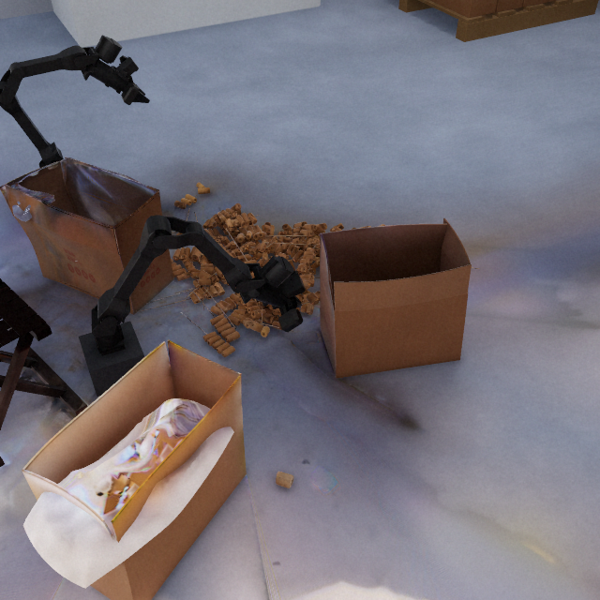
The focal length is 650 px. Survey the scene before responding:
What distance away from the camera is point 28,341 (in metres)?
1.482

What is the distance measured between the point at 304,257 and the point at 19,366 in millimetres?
893

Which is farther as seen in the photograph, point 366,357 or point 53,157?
point 53,157

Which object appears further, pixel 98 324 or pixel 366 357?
pixel 366 357

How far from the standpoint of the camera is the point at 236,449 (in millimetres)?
1426

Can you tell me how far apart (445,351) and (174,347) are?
0.764m

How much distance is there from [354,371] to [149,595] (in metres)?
0.748

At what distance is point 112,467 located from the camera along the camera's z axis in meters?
1.187

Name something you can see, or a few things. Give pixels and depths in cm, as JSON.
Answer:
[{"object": "dark stand", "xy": [26, 317], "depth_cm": 146.4}, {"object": "open brown cardboard box", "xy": [411, 307], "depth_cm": 161.7}]

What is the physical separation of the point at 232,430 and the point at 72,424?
31.5 cm

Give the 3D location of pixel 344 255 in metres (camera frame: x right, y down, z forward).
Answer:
(0.118, -0.118, 1.731)

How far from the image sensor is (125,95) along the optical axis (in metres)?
2.069

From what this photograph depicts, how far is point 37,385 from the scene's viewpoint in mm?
1600

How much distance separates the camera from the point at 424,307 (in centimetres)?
162.6

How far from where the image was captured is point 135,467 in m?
1.195

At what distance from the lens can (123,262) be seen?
5.902 ft

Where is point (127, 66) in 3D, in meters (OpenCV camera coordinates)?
(-0.553, -0.747, 2.079)

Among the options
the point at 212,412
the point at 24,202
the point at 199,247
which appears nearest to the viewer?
the point at 212,412
